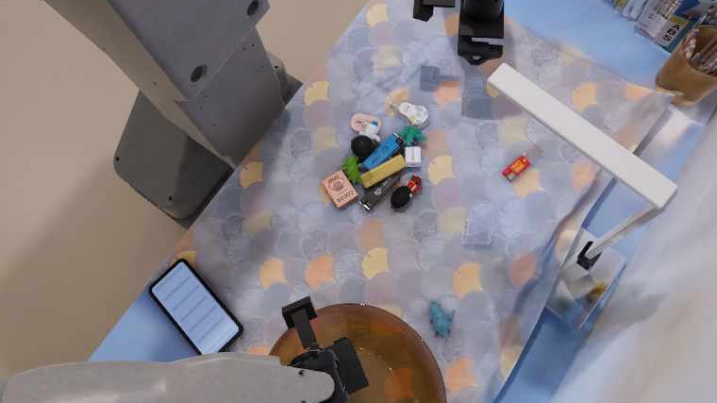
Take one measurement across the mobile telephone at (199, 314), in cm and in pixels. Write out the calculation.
True size ≈ 16.5 cm
Endpoints: (163, 272), (227, 348)
Size in pixels = √((227 − 163)² + (348 − 272)²) = 99 px
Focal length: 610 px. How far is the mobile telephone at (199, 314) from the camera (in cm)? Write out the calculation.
Depth = focal length × true size / size in pixels = 610 × 16.5 / 99 = 101.7 cm
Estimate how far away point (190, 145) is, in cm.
145.2
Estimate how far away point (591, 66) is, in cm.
109.0
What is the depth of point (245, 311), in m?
0.99
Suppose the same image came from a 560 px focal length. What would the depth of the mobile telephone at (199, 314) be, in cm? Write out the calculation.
Depth = focal length × true size / size in pixels = 560 × 16.5 / 99 = 93.3 cm
